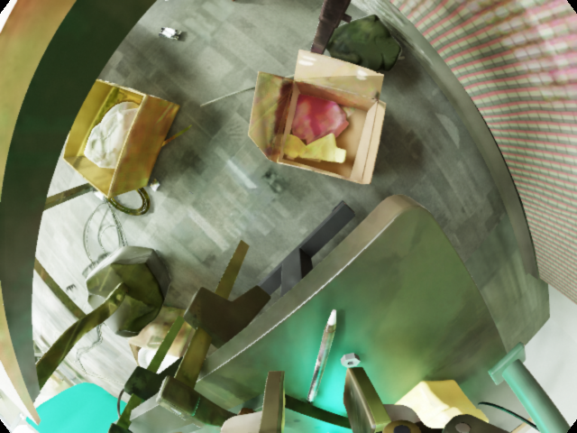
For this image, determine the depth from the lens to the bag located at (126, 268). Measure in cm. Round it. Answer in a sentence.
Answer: From where the picture was taken, the bag located at (126, 268) is about 73 centimeters away.
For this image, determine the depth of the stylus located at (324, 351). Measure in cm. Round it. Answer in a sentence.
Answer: From where the picture was taken, the stylus located at (324, 351) is about 13 centimeters away.
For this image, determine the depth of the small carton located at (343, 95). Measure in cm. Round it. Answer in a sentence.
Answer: From where the picture was taken, the small carton located at (343, 95) is about 68 centimeters away.
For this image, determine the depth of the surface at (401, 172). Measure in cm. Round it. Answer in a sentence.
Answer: From where the picture was taken, the surface at (401, 172) is about 86 centimeters away.
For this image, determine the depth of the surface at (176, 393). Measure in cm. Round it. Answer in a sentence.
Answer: From where the picture was taken, the surface at (176, 393) is about 12 centimeters away.
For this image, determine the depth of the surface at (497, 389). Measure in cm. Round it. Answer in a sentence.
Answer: From where the picture was taken, the surface at (497, 389) is about 18 centimeters away.
